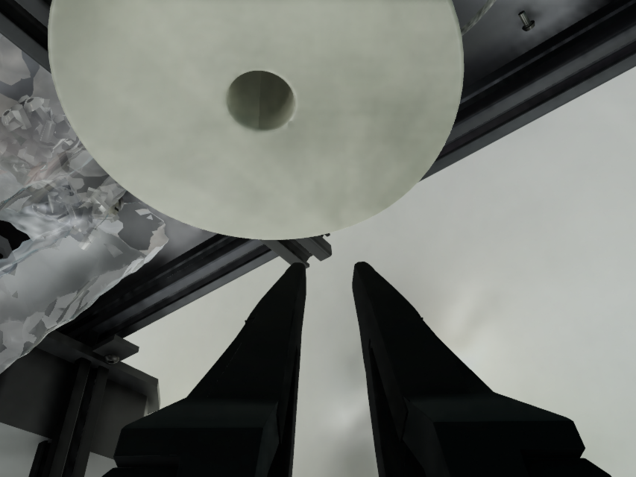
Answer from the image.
Q: distance between the point at (109, 434) and the point at (428, 95)? Use mm.
=> My estimate is 274 millimeters.
How far away from the viewer does the point at (121, 320) sit? Use mm.
=> 307 millimeters from the camera.
Is the point at (378, 179) further back in the scene than the point at (581, 466)?
=> yes
